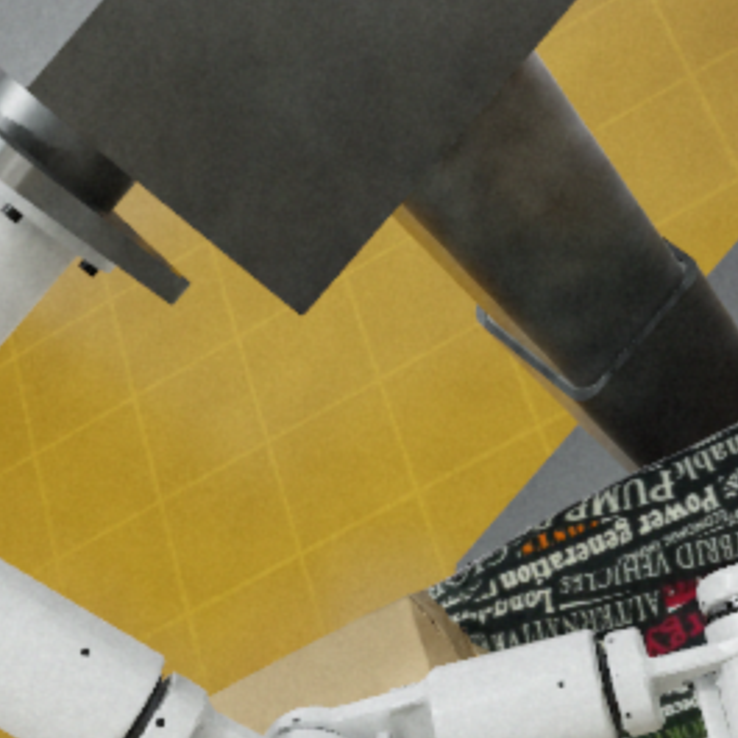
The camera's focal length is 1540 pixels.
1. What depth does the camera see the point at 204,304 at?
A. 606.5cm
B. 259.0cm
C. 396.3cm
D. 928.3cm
B
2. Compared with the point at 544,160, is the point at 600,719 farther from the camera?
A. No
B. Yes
A
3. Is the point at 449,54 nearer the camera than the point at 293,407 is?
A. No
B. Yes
B
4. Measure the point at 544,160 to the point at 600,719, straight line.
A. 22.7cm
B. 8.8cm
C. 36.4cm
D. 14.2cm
C
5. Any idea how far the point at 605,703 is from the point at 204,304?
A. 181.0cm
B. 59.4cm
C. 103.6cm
A
